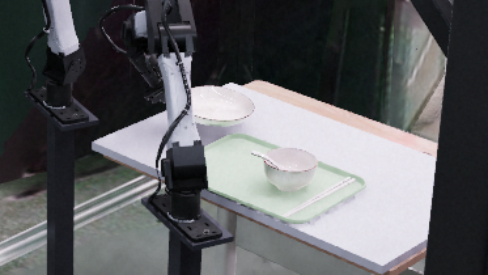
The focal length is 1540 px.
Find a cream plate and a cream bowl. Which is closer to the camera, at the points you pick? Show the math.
Cream plate: pixel (226, 110), depth ≈ 358.1 cm
Cream bowl: pixel (283, 178), depth ≈ 325.3 cm
Comparison: 325.3 < 358.1
Answer: cream bowl
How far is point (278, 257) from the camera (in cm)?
384.8
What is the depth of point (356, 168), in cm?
342.1
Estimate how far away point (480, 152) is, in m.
1.796
